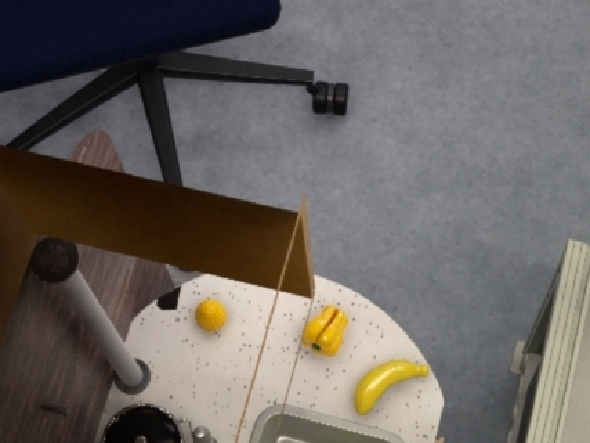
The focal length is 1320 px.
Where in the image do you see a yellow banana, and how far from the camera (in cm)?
[373, 382], 154.6 cm

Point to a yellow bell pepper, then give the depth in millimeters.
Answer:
(332, 321), 1565 millimeters

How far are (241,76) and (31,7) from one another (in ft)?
1.548

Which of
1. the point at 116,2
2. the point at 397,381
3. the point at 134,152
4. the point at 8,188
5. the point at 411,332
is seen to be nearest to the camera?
the point at 8,188

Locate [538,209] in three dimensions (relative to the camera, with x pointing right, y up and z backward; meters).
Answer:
(0.411, 0.020, -2.243)

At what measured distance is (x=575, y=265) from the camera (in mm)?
1611

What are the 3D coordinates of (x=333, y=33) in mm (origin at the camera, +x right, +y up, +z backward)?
(69, 336, -2383)

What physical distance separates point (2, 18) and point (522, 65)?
0.952m

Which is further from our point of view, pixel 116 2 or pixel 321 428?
pixel 116 2

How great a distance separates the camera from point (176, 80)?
2.365 meters

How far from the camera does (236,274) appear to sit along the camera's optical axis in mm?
1146

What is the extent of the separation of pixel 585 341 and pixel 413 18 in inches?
36.54

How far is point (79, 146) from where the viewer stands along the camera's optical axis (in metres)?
1.265

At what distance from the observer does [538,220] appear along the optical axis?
2.236 m

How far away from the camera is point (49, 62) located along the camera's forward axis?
182.4 cm

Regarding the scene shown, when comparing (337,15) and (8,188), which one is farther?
(337,15)

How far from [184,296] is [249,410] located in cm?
16.5

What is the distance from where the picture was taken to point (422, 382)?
1574 mm

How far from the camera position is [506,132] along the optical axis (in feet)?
7.536
